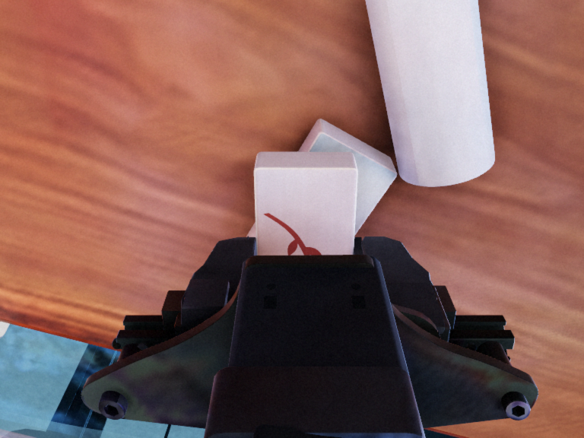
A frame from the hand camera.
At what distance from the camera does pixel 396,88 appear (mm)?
162
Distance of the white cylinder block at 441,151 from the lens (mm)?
165
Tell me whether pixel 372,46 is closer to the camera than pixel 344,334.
no
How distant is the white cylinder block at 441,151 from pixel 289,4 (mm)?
64
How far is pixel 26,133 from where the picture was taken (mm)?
193
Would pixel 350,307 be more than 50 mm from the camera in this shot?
yes
